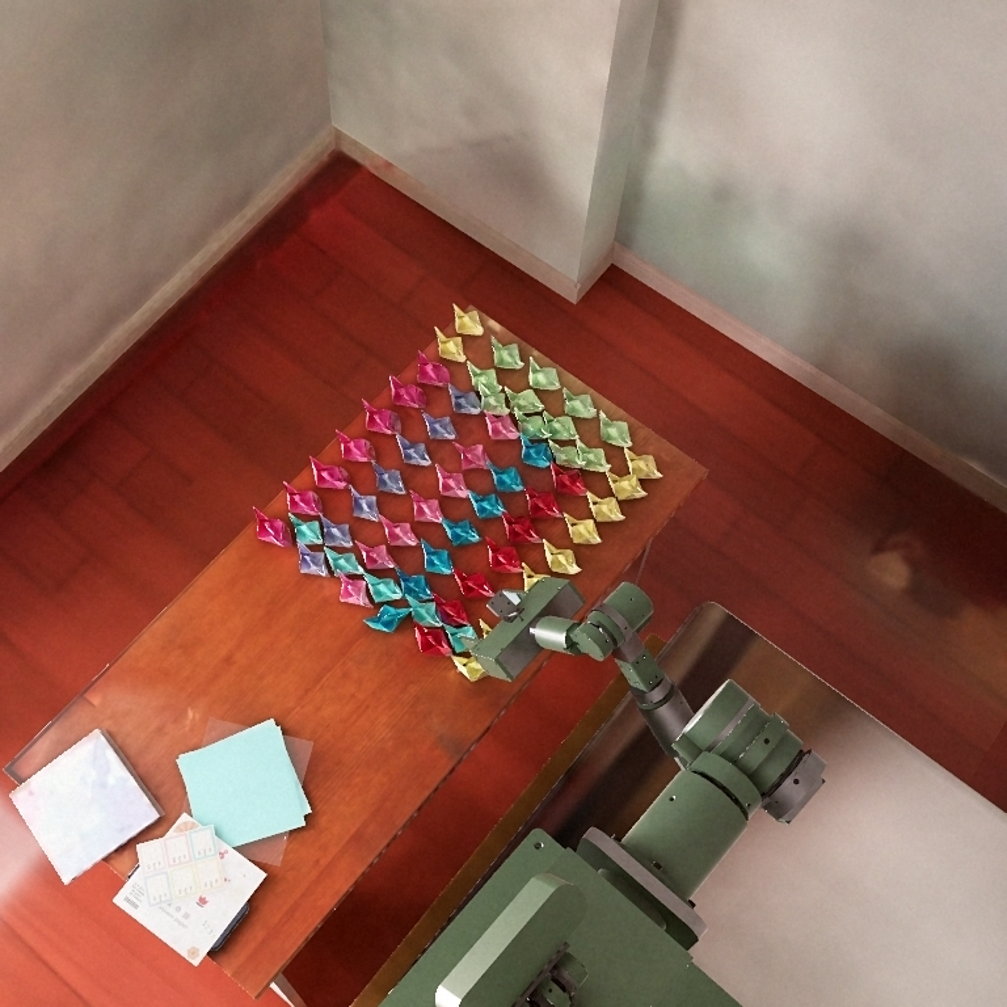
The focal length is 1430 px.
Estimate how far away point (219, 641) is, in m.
2.123
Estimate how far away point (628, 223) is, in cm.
320.3
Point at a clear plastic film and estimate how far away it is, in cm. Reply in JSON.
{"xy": [256, 850], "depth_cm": 199.3}
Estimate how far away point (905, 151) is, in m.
2.515
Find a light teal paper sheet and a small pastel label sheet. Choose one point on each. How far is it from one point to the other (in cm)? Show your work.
Light teal paper sheet: at (257, 789), depth ≈ 202.4 cm
Small pastel label sheet: at (180, 868), depth ≈ 196.6 cm
Difference in the image plane ≈ 13.6 cm
Depth difference = 202.4 - 196.6 = 5.8 cm
Distance = √(difference in the image plane² + depth difference²) = √(13.6² + 5.8²) = 14.8 cm
